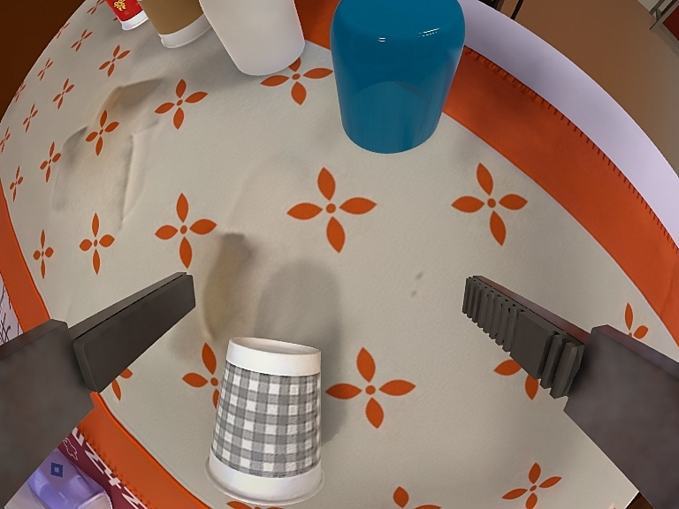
How far does the camera sit from the blue plastic cup located at (392, 77)?
116 mm.
How far does the camera sit from the point at (242, 447)?
126 mm.
How far does the camera sit from the grey checked paper cup located at (283, 383)?
139 mm.
